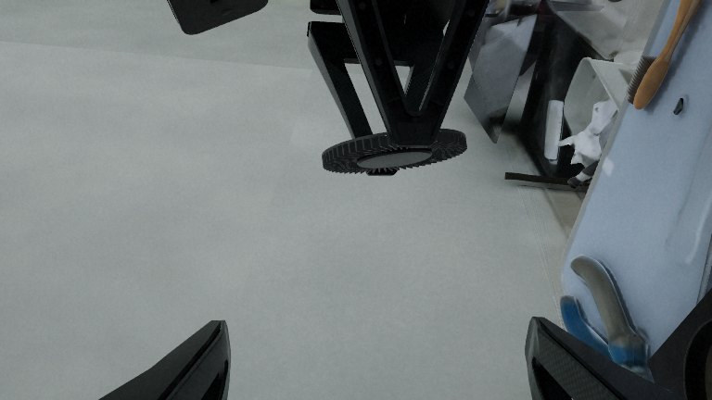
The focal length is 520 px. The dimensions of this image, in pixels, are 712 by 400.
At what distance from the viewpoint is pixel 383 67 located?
187 mm

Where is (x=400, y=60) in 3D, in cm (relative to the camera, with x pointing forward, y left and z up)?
(25.4, -2.2, 6.8)

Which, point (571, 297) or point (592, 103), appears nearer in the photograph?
point (571, 297)

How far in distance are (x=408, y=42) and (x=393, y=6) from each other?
1.8 cm

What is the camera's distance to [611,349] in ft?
1.036

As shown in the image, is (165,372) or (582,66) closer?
(165,372)

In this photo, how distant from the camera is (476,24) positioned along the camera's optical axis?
7.21 inches

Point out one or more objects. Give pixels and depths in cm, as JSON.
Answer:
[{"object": "wooden-handled brush", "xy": [653, 71], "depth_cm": 30.1}, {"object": "black round fan impeller", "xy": [349, 157], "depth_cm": 20.0}]

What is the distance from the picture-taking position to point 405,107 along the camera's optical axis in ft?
0.600

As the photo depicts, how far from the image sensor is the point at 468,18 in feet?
0.605

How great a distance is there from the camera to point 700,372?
254mm

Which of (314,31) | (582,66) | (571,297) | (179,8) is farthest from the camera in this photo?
(582,66)

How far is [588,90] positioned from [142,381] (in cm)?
88.6

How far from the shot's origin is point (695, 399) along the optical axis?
255 mm

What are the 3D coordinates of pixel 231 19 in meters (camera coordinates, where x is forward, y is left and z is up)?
(0.242, 0.058, 0.083)

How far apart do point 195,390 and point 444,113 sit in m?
0.120

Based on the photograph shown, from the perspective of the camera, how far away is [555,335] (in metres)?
0.136

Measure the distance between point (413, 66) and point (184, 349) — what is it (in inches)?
7.16
